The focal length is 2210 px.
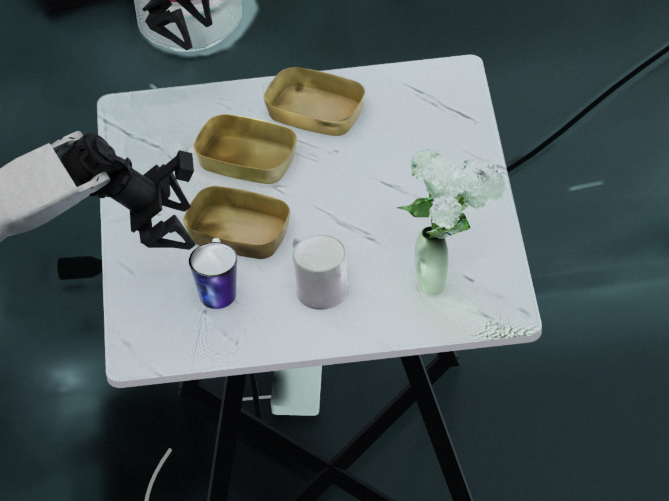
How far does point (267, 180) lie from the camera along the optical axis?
380.9 centimetres

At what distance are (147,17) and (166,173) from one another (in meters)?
0.501

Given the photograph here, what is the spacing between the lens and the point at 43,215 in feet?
11.069

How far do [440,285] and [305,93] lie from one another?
0.561 m

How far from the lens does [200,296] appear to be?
3.606 metres

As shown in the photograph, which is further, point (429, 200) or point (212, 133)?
point (212, 133)

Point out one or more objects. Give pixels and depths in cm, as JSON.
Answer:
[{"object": "blue-purple mug", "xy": [217, 280], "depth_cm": 355.7}, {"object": "gold container", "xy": [329, 105], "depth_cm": 395.3}, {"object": "white flowers", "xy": [455, 182], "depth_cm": 340.4}, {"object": "pale green vase", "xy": [431, 266], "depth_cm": 355.3}, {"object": "white mug", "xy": [312, 261], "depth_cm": 363.3}]

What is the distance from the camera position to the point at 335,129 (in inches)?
152.72

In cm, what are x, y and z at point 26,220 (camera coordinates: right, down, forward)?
(-46.5, -4.6, 334.8)

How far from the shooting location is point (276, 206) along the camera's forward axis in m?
3.741

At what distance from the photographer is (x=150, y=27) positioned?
3.845 meters

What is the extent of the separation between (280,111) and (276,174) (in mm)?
149

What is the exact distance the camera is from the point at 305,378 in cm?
444.3

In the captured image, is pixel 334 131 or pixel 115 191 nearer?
pixel 115 191

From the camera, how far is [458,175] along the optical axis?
340.6cm

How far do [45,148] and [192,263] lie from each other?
344 millimetres

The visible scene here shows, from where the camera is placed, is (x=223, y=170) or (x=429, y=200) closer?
(x=429, y=200)

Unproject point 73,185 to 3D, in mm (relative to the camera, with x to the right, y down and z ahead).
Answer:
(-397, -100, 3365)
